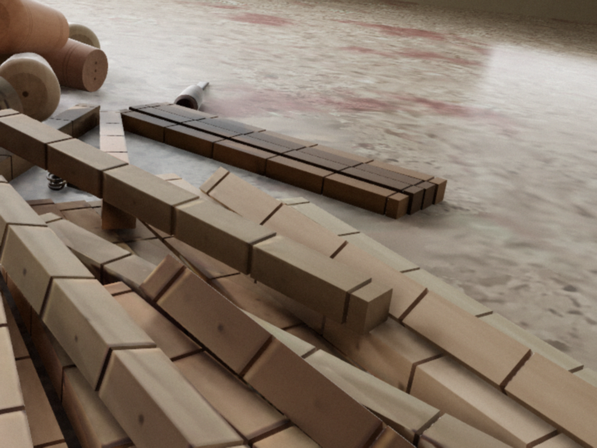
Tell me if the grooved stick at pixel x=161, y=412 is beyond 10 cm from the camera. yes
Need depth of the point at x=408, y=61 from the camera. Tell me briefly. Around 152.1 cm.
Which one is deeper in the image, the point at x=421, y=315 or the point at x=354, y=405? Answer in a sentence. The point at x=421, y=315 is more distant.
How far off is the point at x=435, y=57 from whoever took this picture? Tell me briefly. Close to 162.7 cm.
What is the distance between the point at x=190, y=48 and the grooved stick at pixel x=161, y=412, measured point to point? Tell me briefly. Somewhere around 114.8 cm.
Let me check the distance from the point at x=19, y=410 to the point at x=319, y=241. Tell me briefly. roughly 19.9 cm
